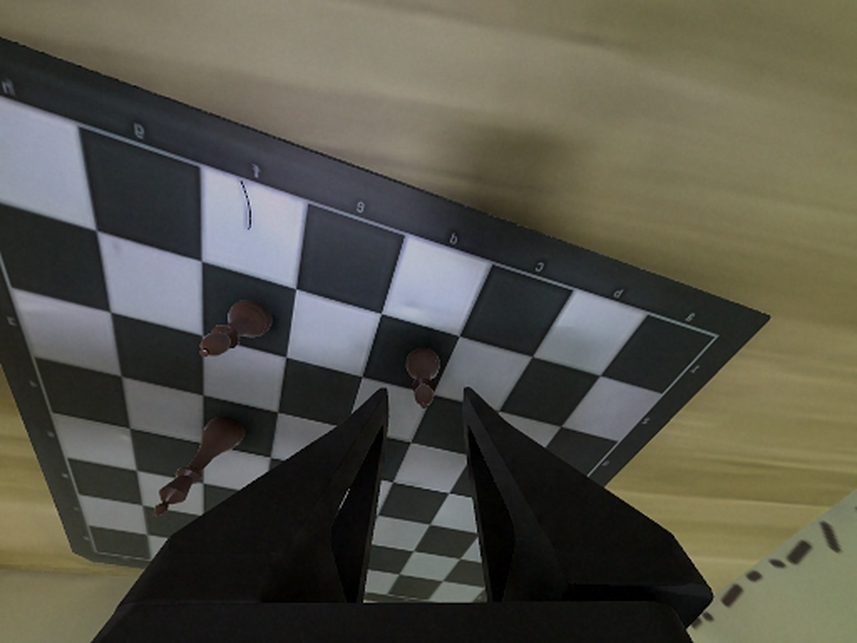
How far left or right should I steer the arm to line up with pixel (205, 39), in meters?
I'd say 0.076 m to the left.

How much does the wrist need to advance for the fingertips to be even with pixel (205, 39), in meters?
I'd say 0.038 m.

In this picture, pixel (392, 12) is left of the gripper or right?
Should be left.

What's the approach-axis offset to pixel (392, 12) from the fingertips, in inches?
Around 1.5 in to go.

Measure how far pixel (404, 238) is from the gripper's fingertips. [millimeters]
My estimate: 66 mm.

